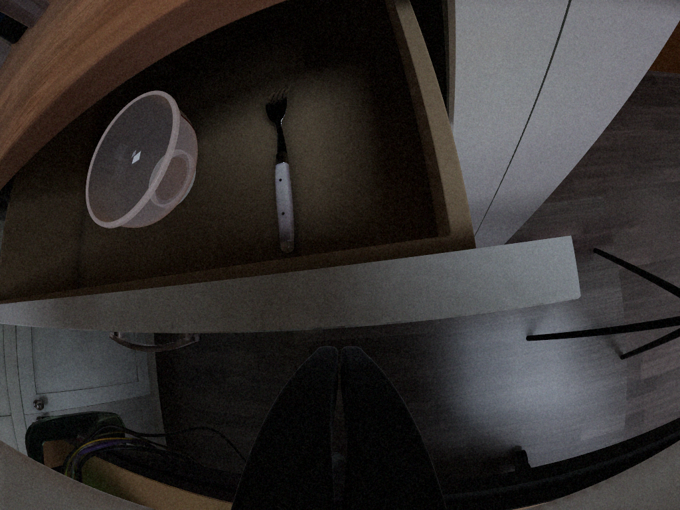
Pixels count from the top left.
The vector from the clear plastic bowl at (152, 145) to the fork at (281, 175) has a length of twenty-one centimetres.
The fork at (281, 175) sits thirty-one centimetres from the camera.
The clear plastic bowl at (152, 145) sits thirty-six centimetres from the camera.
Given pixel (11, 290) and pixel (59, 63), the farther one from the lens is pixel (11, 290).
